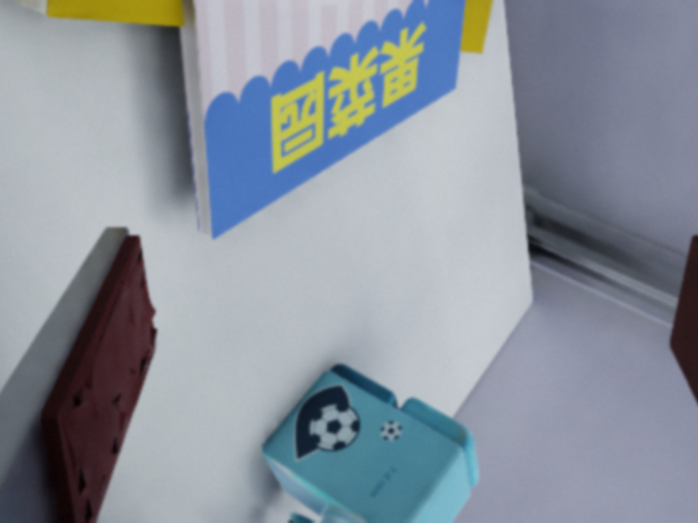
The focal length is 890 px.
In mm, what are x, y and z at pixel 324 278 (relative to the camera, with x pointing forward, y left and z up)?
(384, 11, -7)

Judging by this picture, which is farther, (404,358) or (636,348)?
(636,348)

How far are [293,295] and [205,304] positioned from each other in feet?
0.18

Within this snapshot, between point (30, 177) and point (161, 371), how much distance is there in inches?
4.04

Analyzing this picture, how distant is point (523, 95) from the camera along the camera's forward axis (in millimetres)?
554

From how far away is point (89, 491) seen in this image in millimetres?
111

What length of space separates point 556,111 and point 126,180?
1.138 ft

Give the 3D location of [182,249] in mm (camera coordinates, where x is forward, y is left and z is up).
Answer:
(301, 56, 4)

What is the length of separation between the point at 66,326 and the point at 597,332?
1.742 feet

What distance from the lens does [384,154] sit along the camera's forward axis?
381 millimetres

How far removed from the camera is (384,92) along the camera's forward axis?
0.32m

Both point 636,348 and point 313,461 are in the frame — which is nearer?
point 313,461

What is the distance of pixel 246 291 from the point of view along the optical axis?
0.34 m

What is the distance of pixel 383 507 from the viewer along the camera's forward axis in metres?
0.37

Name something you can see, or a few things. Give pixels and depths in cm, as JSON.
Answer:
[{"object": "blue pencil sharpener", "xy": [427, 458], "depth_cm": 37.8}]

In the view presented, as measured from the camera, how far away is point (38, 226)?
0.814ft

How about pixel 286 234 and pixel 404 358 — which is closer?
pixel 286 234

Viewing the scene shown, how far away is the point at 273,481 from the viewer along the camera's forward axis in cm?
42.3
